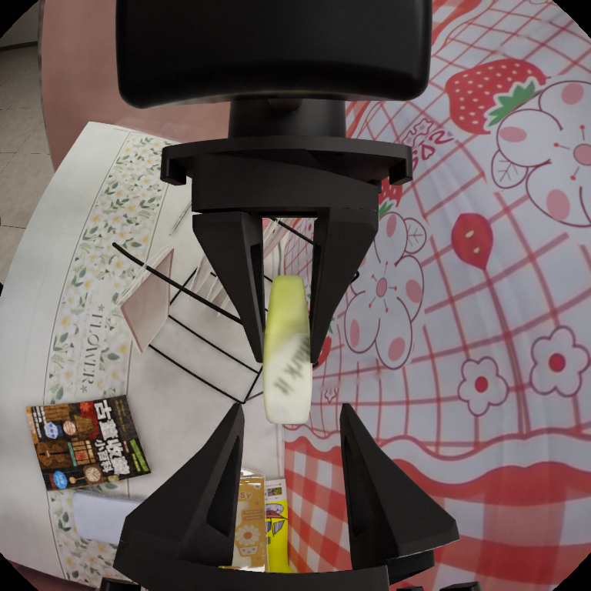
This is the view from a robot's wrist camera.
### Planning a pinch grasp: is the yellow highlighter at (282, 366) narrower than the 0.04 m finger gap? Format: JSON
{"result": true}

### The yellow highlighter at (282, 366) — real length? Give it in meters. Format: JSON
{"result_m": 0.047}

### Report the depth value at the yellow highlighter at (282, 366). Give it in meters. Format: JSON
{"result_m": 0.133}

